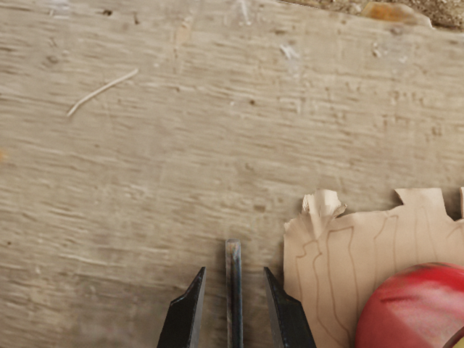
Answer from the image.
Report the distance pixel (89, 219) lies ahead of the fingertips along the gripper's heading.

1.8 centimetres

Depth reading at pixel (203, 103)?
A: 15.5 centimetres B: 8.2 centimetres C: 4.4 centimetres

A

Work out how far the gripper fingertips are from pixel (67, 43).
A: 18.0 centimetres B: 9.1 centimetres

A

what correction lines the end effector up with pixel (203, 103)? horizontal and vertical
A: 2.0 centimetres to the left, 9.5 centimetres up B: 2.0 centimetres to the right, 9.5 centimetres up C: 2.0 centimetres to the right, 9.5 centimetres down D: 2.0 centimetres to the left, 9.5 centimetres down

A

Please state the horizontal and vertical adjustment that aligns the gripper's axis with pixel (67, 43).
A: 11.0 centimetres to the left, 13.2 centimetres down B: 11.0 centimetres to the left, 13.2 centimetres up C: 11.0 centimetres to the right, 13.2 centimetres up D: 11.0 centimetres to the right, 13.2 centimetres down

B

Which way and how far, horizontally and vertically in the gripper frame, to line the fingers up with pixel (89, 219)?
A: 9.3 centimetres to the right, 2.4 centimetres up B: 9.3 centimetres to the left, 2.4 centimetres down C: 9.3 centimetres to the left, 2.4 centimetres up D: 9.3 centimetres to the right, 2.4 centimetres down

C

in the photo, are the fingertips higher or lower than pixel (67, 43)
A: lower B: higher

A

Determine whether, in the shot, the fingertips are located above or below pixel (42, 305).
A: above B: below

A

